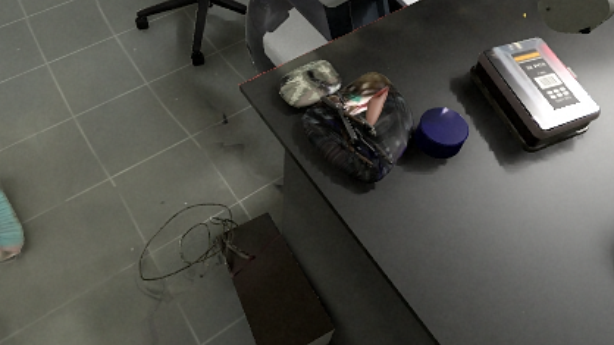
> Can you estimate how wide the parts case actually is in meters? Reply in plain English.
The real-world width of the parts case is close to 0.126 meters.
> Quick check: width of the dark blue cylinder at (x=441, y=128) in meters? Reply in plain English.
Width-wise, the dark blue cylinder at (x=441, y=128) comes in at 0.065 meters.
